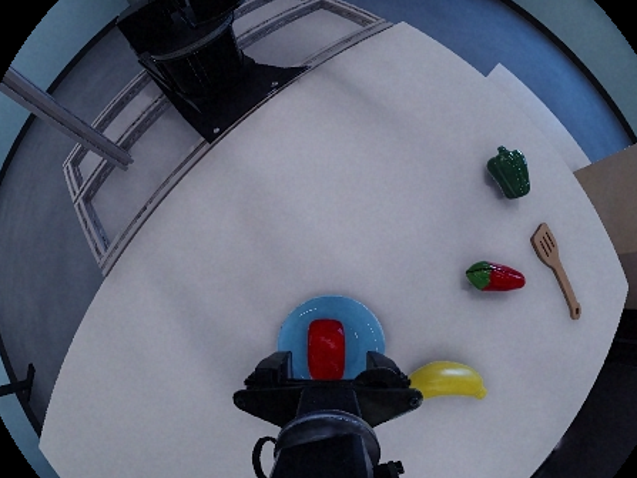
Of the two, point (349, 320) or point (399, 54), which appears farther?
point (399, 54)

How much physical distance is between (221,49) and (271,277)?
9.08 inches

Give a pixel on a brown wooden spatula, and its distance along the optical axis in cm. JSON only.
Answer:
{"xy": [547, 251], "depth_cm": 20.9}

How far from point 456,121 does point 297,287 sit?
0.257 metres

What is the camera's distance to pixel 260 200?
0.234 m

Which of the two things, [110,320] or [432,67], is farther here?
[432,67]

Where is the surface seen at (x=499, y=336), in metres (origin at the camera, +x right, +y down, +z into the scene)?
(0.190, 0.100, 0.203)

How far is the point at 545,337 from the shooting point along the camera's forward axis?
0.198 metres

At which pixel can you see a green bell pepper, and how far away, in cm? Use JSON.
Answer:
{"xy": [508, 180], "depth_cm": 20.3}

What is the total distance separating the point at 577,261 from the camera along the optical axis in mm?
211

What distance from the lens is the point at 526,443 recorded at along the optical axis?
0.172 metres

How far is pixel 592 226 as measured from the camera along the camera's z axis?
0.714 ft

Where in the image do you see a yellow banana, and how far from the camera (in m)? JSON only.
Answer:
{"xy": [449, 381], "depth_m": 0.170}

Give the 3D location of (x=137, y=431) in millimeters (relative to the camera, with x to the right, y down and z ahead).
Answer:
(-234, 239, 193)

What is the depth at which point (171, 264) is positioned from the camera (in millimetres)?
227

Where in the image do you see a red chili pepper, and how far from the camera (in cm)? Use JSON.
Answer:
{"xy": [495, 278], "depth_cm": 18.7}

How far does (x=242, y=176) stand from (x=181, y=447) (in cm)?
31.7

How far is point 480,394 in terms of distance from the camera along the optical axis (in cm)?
17.5

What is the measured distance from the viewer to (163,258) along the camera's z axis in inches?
8.98

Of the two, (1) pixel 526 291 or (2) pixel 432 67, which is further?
(2) pixel 432 67

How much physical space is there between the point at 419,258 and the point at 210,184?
218 mm
